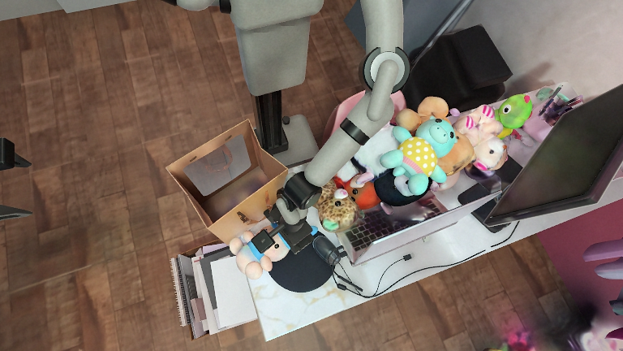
| the spot at pixel (328, 43) depth from viewpoint | 2.18 meters. |
| far object the turquoise plush toy at (406, 162) vs the spot at pixel (75, 218) | The spot at pixel (75, 218). |
| the brown paper gift bag at (215, 166) distance to camera | 0.83 meters. |
